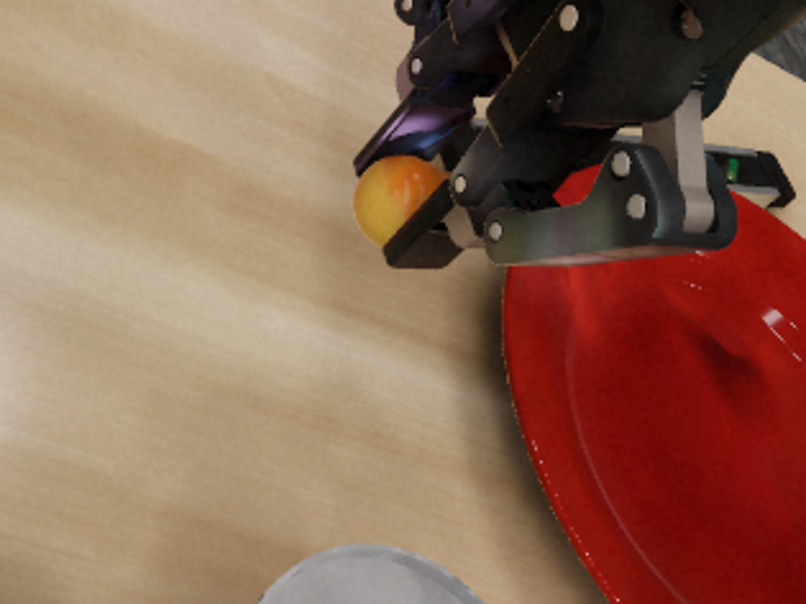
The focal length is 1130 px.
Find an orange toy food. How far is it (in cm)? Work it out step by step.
Position in the image: (385, 180)
Opposite edges: (358, 225), (422, 159)
Size in pixels = sqrt((422 - 358)**2 + (225 - 159)**2) = 92 px
Real size ~ 2.7 cm
Depth = focal length * real size / size in pixels = 1130 * 2.7 / 92 = 33.2 cm
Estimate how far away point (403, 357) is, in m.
0.414
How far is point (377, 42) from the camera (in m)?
0.519
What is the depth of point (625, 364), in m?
0.470
